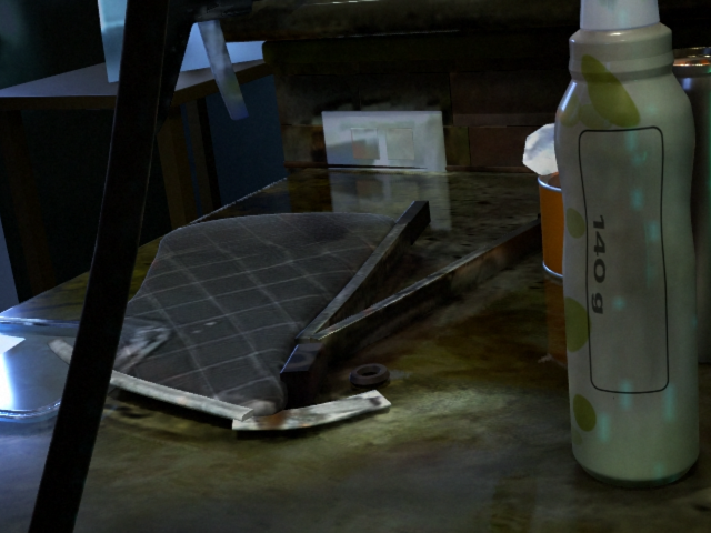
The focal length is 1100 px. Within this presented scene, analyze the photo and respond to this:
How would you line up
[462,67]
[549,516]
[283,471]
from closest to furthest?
[549,516], [283,471], [462,67]

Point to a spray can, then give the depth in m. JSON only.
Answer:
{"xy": [646, 133], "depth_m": 0.402}

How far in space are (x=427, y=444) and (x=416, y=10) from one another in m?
0.466

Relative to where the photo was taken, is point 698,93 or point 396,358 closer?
point 698,93

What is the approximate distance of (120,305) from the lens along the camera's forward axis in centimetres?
10.8

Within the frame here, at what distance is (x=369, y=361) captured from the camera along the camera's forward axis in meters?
0.608

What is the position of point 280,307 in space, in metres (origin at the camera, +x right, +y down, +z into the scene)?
(-0.045, 0.024, 0.658)

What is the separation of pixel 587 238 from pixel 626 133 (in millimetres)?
45

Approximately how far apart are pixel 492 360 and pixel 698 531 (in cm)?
18.8

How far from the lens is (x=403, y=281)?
2.391 ft

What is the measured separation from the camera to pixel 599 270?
424 mm

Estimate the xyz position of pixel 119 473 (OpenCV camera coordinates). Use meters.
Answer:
(-0.111, 0.097, 0.514)

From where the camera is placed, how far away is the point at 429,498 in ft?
1.521

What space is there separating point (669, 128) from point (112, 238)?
331 millimetres

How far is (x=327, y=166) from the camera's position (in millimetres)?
1066

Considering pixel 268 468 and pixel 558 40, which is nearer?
pixel 268 468

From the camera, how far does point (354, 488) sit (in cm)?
47.8

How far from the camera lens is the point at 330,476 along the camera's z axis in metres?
0.490
